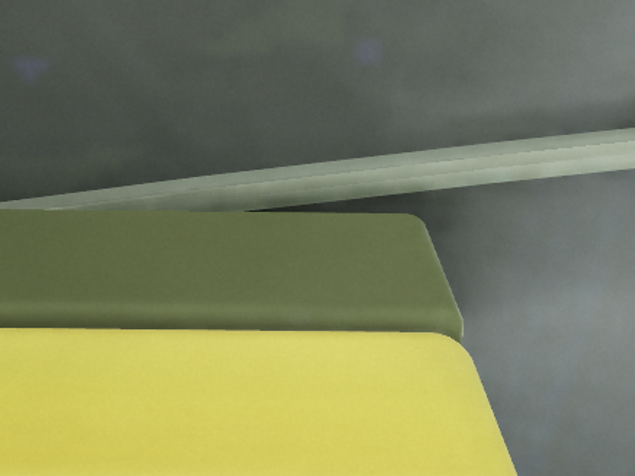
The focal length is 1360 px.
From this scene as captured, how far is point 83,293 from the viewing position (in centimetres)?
15.2

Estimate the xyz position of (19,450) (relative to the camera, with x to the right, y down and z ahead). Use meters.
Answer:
(-0.029, 0.021, 0.130)

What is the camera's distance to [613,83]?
19.2cm

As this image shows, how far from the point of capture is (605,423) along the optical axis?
0.23 meters

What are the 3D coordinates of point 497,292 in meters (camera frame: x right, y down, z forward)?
(0.027, 0.008, 0.211)

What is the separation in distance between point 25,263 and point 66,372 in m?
0.02

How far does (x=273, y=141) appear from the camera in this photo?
192 millimetres

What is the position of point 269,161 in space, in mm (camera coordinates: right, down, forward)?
(-7, -11, 194)

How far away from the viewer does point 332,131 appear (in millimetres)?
192

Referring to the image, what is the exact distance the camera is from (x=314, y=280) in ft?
0.51

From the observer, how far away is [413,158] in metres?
0.19

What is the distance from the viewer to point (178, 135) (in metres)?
0.19

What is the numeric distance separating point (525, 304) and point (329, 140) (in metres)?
0.04

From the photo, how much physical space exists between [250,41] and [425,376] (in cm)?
6.1

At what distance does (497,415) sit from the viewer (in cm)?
22.6
